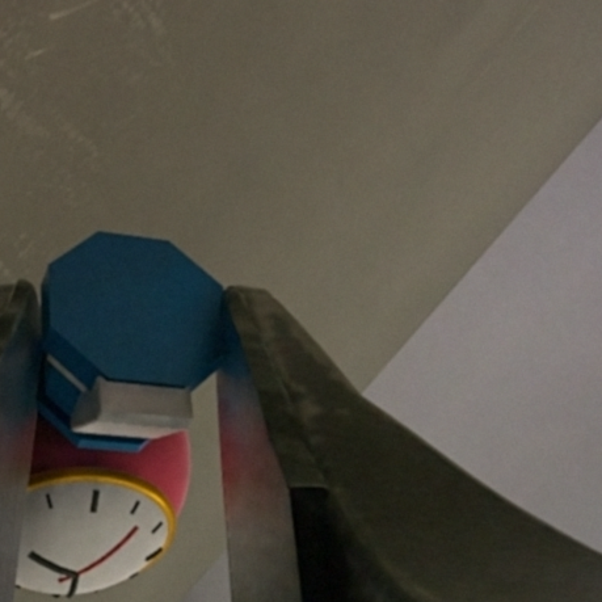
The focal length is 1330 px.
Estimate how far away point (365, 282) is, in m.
0.519
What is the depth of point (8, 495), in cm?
12.8
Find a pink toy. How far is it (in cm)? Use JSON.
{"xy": [139, 366], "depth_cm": 13.5}
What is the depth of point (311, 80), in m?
0.370
